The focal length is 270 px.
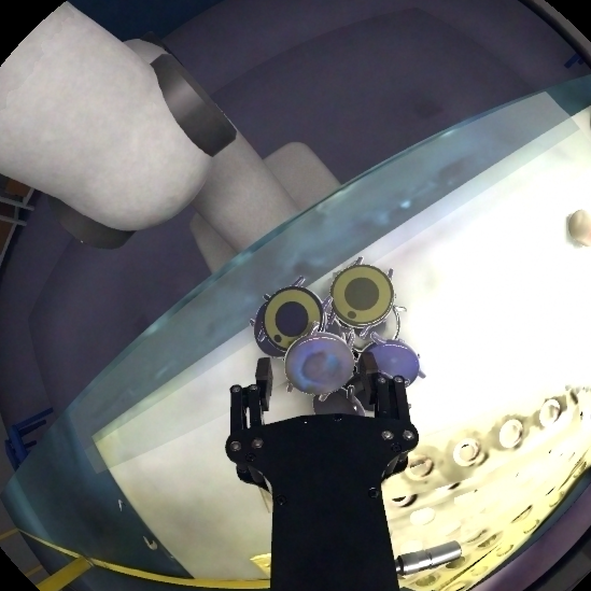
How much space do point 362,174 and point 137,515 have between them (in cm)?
55.5

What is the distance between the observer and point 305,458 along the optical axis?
100 mm

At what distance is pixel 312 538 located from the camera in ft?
0.218

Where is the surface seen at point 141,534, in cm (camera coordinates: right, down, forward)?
(-26.8, 39.7, 26.9)

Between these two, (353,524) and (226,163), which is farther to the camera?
(226,163)

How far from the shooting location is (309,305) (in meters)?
0.187

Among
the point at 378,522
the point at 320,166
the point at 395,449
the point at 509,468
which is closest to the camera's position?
the point at 378,522

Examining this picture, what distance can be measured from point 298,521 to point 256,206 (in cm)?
47.9

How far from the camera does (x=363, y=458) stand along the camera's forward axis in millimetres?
97

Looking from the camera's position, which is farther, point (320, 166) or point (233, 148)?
point (320, 166)

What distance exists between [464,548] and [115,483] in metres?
0.486

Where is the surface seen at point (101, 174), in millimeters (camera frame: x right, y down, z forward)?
(-120, -76, 125)

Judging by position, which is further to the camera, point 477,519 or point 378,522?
point 477,519

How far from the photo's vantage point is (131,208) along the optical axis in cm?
15.8

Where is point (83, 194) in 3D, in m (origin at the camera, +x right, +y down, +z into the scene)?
(-0.141, -0.068, 0.130)

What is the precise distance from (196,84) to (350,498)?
240 millimetres

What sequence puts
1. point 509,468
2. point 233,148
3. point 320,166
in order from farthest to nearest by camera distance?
point 320,166
point 233,148
point 509,468

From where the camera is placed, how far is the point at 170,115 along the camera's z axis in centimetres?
13.6

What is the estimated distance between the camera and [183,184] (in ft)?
0.573

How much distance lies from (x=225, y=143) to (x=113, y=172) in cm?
9.2

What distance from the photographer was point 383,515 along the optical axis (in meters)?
0.072

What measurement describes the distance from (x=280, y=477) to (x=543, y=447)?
0.817 ft

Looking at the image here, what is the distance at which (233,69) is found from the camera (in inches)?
47.25
